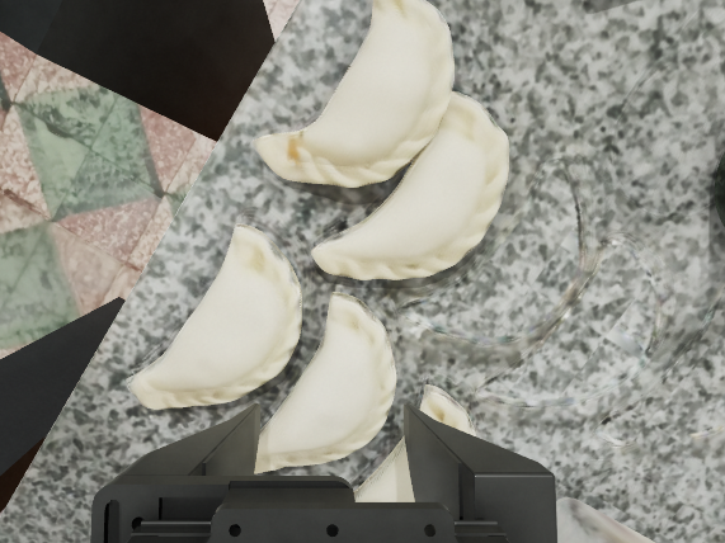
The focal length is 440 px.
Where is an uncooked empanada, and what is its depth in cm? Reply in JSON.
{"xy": [432, 197], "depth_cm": 19.0}
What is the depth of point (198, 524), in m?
0.099
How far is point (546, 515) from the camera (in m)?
0.108
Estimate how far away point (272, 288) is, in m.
0.201
